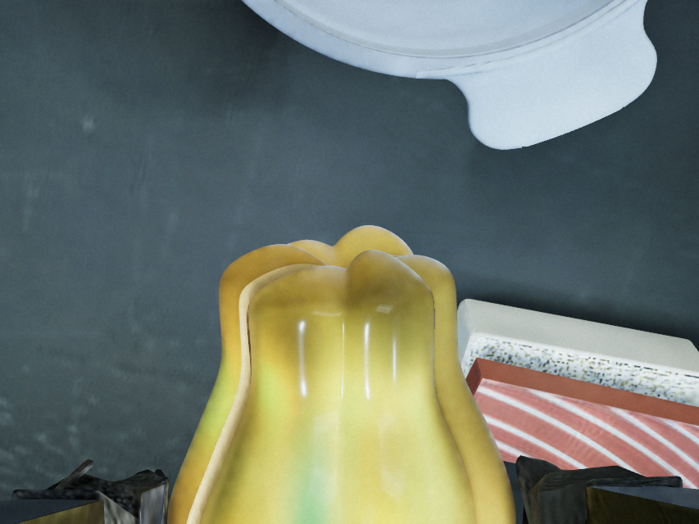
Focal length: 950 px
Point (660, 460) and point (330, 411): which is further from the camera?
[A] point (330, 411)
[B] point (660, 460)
B
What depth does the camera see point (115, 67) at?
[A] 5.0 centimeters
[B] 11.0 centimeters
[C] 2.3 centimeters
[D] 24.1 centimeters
D
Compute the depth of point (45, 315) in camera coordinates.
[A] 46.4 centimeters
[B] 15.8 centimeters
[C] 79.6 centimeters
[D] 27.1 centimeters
D
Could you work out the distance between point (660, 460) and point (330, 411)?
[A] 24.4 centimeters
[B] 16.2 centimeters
B
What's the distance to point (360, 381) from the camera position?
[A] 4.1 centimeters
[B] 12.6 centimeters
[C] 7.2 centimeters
B
